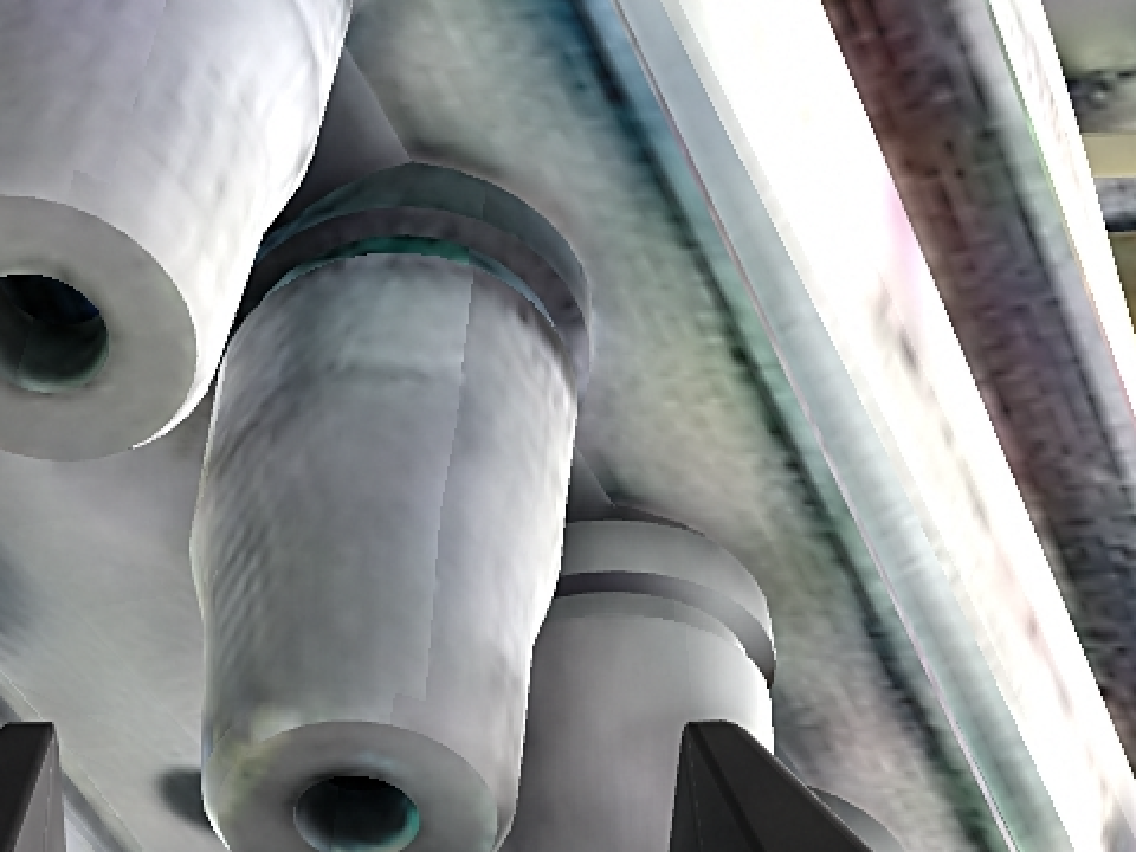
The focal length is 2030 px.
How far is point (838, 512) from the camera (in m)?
0.147
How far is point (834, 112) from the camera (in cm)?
14.7
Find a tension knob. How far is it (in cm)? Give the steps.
Position in the image: (323, 465)
Endpoints: (196, 496), (560, 553)
Apparent span = sqrt((560 - 196)**2 + (553 - 496)**2) = 368 px
Real span ~ 2.2 cm
Distance from the camera = focal length * real span / apparent span = 2030 * 2.2 / 368 = 12.1 cm
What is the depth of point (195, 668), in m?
0.173
